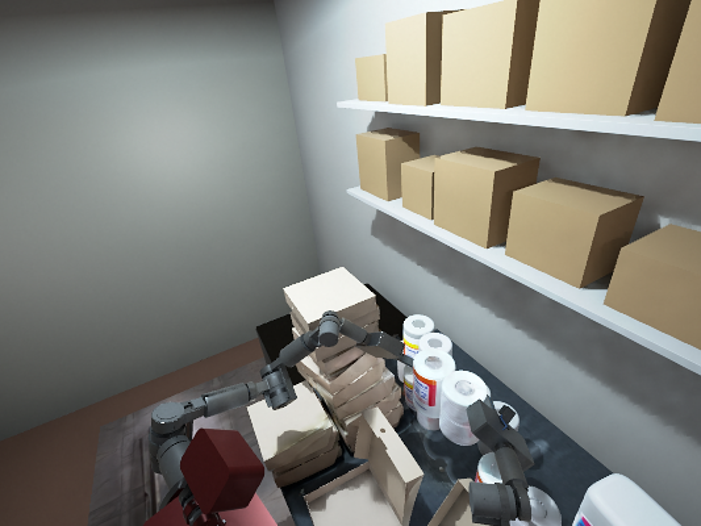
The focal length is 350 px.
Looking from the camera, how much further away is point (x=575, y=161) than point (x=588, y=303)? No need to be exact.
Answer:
The gap is 0.14 m.
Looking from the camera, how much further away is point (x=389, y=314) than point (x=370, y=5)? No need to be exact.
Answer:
The gap is 0.50 m.
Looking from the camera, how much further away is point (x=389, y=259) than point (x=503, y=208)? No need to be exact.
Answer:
The gap is 1.03 m.
